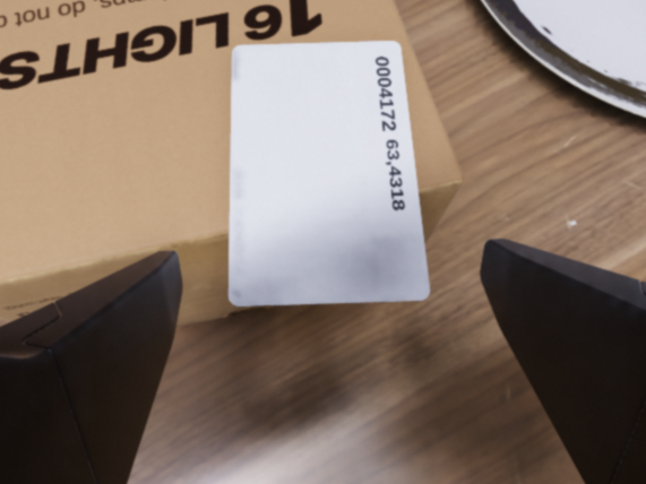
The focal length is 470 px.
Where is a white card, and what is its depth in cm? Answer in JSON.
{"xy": [347, 160], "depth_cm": 13.7}
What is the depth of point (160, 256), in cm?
10.3
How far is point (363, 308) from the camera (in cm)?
21.5
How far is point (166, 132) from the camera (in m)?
0.142
